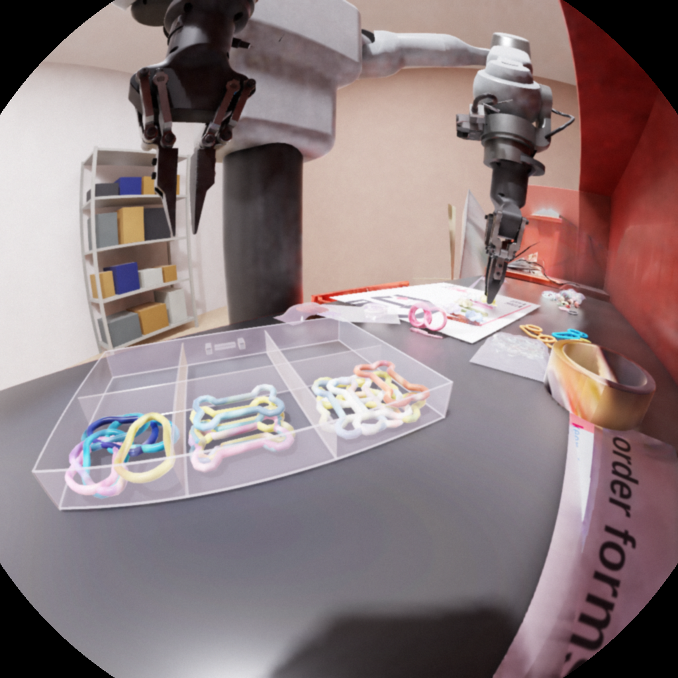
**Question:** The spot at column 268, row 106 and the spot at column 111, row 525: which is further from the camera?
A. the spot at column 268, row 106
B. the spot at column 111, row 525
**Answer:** A

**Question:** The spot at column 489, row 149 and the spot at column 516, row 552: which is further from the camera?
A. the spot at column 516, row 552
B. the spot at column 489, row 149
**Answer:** B

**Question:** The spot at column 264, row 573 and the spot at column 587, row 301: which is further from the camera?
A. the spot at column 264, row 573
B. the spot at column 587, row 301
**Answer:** B

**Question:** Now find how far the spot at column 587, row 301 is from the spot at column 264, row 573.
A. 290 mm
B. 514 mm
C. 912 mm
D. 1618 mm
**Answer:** C

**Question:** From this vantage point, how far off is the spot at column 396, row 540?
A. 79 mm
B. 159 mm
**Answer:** A

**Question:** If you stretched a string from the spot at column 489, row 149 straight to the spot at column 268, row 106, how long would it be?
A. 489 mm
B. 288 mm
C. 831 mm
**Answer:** B

